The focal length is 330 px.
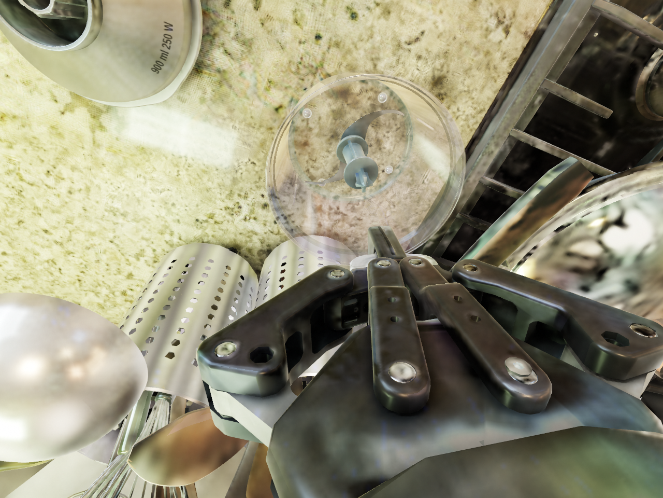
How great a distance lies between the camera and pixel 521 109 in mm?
288

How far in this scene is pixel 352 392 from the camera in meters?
0.075

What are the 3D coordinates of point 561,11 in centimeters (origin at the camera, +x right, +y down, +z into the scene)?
(17.9, -18.5, 25.7)

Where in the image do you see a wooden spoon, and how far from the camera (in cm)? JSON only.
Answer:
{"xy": [176, 454], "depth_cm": 18.2}

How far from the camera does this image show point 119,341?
0.153m

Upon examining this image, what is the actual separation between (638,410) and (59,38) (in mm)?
319

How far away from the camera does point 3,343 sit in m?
0.129

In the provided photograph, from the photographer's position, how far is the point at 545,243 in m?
0.271

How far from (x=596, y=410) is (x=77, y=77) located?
0.312m

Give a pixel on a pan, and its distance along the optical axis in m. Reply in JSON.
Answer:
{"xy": [536, 200], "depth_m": 0.214}

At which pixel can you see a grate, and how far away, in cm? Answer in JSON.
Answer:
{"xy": [561, 50], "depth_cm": 26.4}

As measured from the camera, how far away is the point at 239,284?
0.385m

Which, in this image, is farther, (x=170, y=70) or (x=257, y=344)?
(x=170, y=70)

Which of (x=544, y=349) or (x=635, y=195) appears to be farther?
(x=635, y=195)

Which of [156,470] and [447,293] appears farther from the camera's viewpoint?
[156,470]

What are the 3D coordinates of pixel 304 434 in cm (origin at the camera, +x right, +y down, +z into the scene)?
(-0.5, 3.7, 6.6)

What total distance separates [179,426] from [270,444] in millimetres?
150

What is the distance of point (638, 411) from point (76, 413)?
0.188 metres

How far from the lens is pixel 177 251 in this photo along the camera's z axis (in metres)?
0.351

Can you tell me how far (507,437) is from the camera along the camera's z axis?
6.4cm
